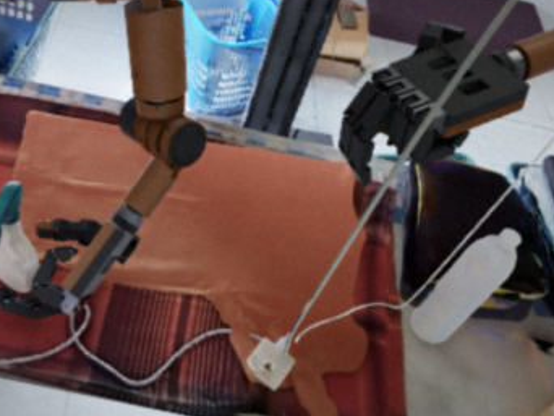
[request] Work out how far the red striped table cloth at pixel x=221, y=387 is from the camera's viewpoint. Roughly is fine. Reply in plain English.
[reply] In camera coordinates, the red striped table cloth at pixel x=221, y=387 has a depth of 1.03 m.
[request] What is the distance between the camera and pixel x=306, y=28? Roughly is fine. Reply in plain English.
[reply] Looking through the camera, pixel x=306, y=28 is about 1.72 m away.
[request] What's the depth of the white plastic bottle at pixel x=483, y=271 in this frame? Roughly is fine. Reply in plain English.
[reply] The white plastic bottle at pixel x=483, y=271 is at a depth of 1.05 m.
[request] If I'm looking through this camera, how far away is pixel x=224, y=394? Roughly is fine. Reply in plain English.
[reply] Pixel x=224, y=394 appears at a camera distance of 1.03 m.
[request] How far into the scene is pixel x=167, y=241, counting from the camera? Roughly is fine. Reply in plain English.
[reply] The z-distance from the camera to pixel x=167, y=241 is 1.18 m.
